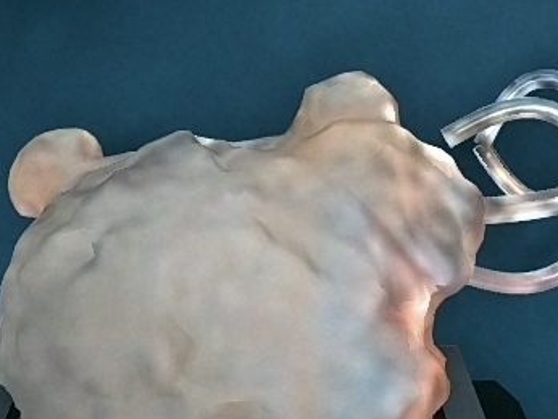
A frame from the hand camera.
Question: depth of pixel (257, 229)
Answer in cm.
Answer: 11.9

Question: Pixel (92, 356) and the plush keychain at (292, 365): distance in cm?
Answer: 2.4

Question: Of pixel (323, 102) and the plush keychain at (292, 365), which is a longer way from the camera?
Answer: pixel (323, 102)

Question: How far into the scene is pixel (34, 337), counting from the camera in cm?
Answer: 11.7

